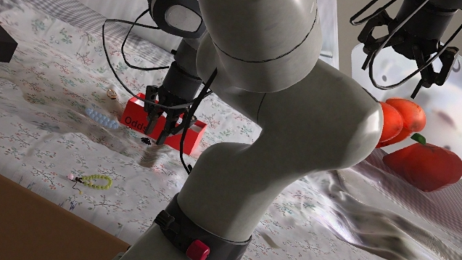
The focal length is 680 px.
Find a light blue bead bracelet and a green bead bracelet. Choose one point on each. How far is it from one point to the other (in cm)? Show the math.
Light blue bead bracelet: pixel (112, 123), depth ≈ 149.7 cm
Green bead bracelet: pixel (86, 178), depth ≈ 118.3 cm
Difference across the image ≈ 10.1 cm
Depth difference = 149.7 - 118.3 = 31.4 cm
Straight-line distance = √(difference across the image² + depth difference²) = √(10.1² + 31.4²) = 33.0 cm
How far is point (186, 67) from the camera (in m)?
1.377
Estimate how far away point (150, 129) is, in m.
1.497
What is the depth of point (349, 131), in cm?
75.6
